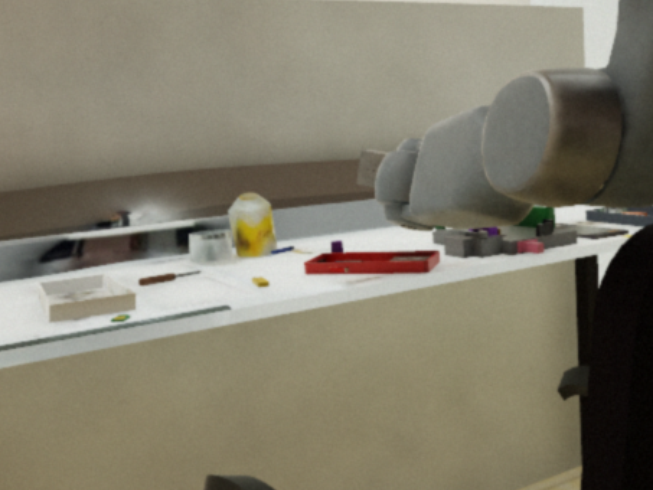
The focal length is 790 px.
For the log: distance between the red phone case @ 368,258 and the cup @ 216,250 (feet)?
around 0.9 feet
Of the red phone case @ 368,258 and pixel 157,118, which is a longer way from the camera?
pixel 157,118
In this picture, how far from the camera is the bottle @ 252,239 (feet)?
around 4.2 feet
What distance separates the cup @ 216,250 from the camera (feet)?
around 4.1 feet
